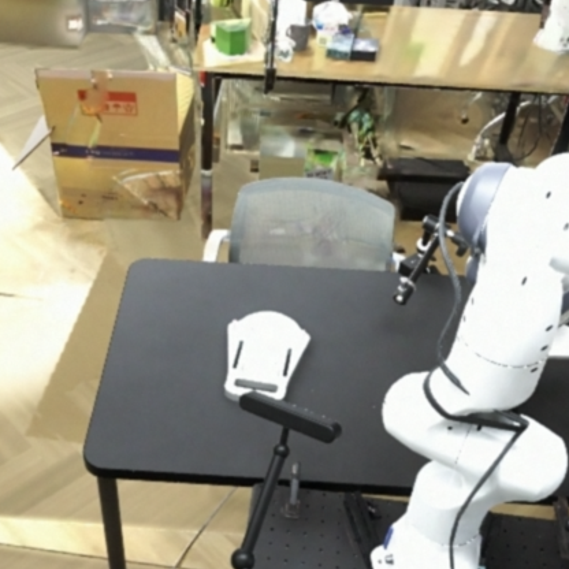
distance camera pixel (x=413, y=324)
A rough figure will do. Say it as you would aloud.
six feet

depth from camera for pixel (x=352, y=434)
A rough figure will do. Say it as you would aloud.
five feet

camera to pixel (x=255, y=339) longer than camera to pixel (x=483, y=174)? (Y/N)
Y

